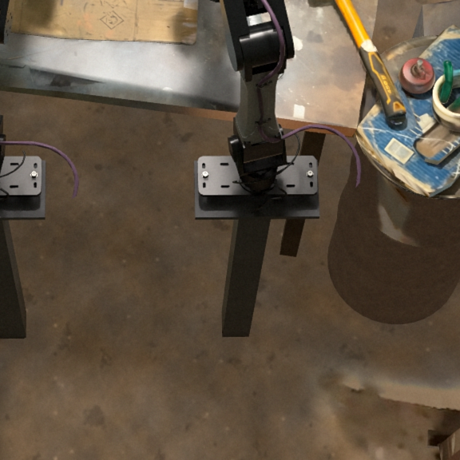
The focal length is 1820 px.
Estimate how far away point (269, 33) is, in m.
2.699
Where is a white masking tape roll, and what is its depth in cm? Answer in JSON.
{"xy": [438, 110], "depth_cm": 310.3}
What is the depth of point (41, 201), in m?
3.042
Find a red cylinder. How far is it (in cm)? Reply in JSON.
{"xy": [422, 78], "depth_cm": 313.7}
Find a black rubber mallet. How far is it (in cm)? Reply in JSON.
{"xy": [390, 91], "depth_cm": 312.6}
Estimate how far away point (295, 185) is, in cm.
304.2
